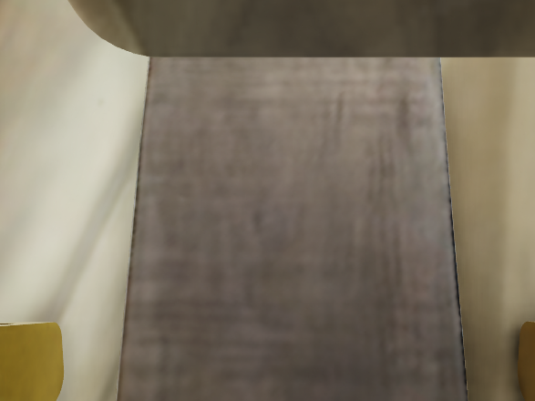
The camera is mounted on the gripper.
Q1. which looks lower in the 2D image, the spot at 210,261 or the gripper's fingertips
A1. The gripper's fingertips.

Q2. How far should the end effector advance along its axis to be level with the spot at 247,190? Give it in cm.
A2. 1.2 centimetres.

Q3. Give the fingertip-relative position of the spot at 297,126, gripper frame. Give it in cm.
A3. 0.2 centimetres to the right, 4.5 centimetres up and 1.8 centimetres forward.

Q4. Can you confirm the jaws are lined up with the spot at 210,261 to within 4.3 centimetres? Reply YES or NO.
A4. YES.

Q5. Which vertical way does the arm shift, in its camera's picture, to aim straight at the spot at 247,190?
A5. Up.

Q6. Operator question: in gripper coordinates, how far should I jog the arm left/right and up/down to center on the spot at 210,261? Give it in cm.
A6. 1.6 centimetres to the left and 1.7 centimetres up.

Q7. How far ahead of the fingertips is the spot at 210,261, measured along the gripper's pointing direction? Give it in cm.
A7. 0.6 centimetres.

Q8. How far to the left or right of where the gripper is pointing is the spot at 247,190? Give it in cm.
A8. 0.9 centimetres to the left.

